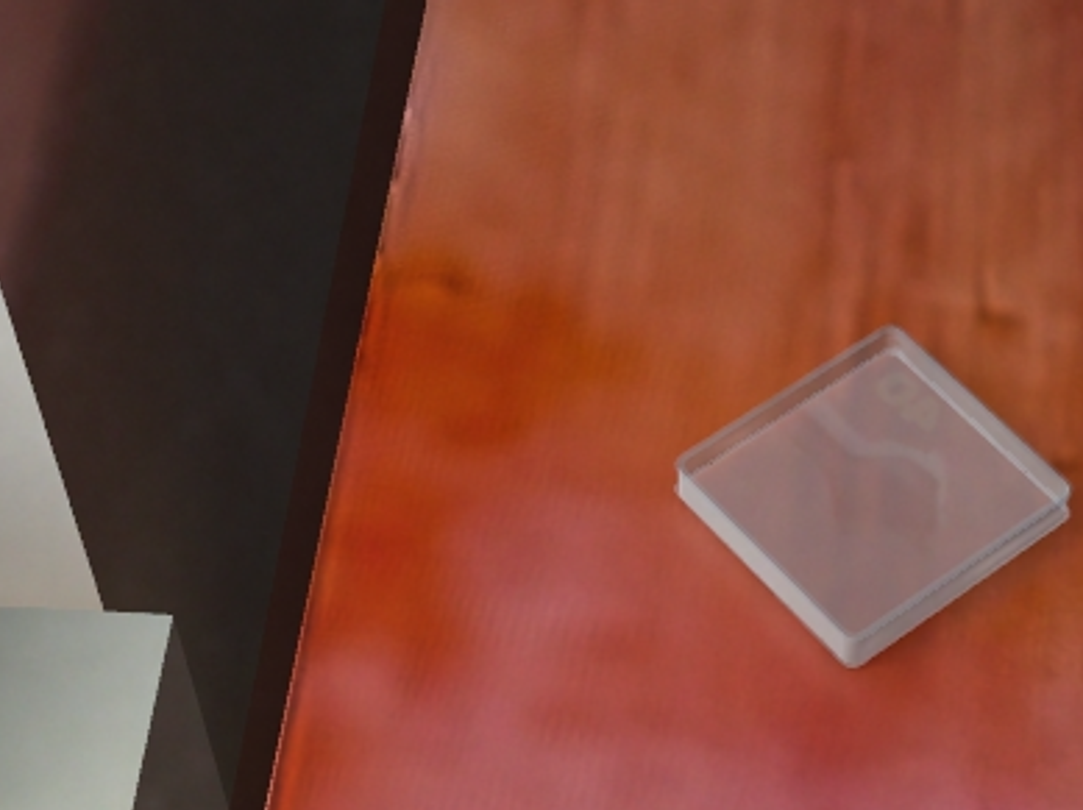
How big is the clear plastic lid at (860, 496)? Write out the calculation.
Actual size ≈ 7.1 cm
Edges: (752, 573), (987, 406)
Apparent size = √((987 - 752)² + (573 - 406)²) = 288 px
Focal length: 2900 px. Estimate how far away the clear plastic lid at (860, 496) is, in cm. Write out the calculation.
Depth = focal length × actual size / apparent size = 2900 × 7.1 / 288 = 71.5 cm
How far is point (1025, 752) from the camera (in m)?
0.643
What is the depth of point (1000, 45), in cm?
76.7
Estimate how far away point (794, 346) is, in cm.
70.7
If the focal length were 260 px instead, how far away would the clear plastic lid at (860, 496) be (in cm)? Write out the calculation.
Depth = focal length × actual size / apparent size = 260 × 7.1 / 288 = 6.4 cm
